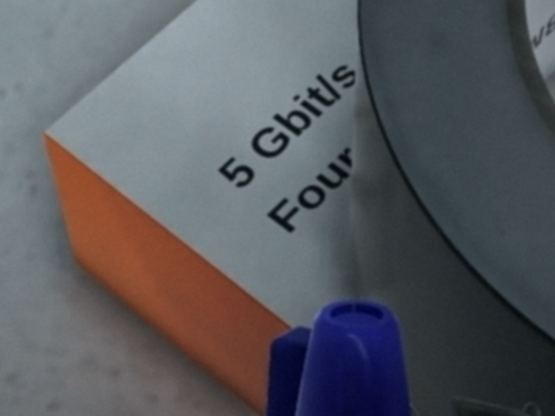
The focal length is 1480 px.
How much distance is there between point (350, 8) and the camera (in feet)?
0.798

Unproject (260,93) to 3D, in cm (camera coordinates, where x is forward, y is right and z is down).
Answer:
(23.5, -0.3, -1.8)

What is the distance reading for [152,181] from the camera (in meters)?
0.227

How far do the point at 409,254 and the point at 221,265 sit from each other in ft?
0.160

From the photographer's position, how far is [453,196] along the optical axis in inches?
6.49

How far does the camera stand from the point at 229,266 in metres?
0.219

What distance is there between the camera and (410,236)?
0.567 ft

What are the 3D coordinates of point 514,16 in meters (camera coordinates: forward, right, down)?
(0.178, 0.028, -0.023)

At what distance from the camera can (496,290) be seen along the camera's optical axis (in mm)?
158

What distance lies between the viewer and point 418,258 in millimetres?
173

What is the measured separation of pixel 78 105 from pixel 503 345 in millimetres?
95

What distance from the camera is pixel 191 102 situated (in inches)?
9.22

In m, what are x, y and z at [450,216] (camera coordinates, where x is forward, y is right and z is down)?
(0.163, 0.019, 0.001)

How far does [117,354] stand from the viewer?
259 millimetres
